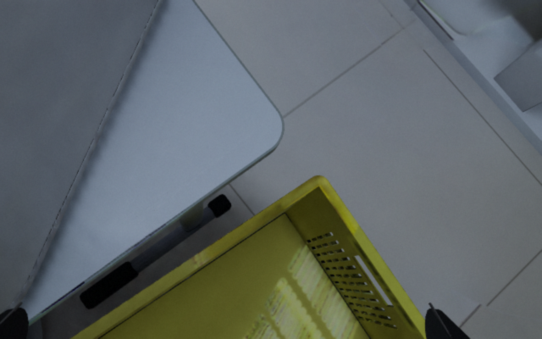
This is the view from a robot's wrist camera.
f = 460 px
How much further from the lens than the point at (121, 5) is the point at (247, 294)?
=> 20.4 inches.
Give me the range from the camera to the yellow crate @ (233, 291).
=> Estimated at 36.4 inches.
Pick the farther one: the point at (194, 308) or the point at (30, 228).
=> Looks like the point at (194, 308).
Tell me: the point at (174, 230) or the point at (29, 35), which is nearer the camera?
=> The point at (29, 35) is closer.
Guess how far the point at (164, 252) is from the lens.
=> Looks like 47.0 inches.
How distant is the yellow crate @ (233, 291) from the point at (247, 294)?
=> ~1.2 inches
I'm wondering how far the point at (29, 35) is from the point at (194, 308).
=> That's roughly 27.6 inches.
